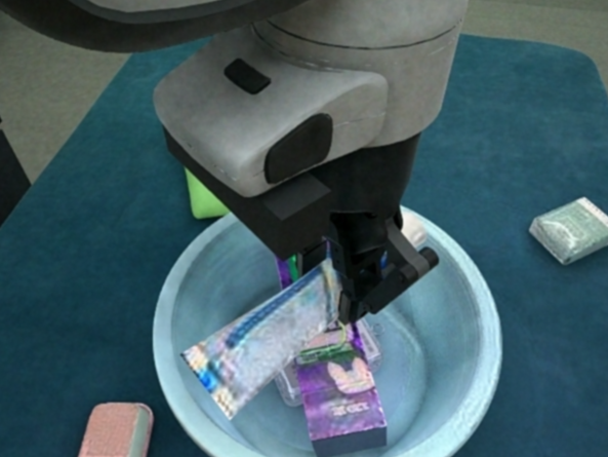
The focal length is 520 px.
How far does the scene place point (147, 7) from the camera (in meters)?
0.139

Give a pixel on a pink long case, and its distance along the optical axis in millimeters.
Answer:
(102, 454), 385 millimeters

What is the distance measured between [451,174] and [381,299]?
366 millimetres

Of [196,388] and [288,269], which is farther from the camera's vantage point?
[288,269]

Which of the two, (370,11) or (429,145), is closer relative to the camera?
(370,11)

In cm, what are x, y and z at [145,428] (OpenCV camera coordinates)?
(-12.6, 15.8, 41.2)

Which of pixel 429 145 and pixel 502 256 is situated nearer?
pixel 502 256

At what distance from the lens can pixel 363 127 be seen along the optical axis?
0.206m

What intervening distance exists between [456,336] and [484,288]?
4.6 centimetres

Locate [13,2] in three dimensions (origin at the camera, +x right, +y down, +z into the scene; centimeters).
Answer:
(-7.7, -6.0, 13.9)

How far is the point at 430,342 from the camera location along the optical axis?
0.457 metres

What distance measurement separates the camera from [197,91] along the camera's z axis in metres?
0.203

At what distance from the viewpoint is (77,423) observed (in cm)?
42.2

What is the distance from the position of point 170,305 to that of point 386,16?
11.04 inches

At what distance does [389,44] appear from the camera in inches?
7.32

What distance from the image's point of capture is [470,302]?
404 millimetres

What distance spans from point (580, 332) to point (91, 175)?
0.549 m

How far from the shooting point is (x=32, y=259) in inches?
20.99
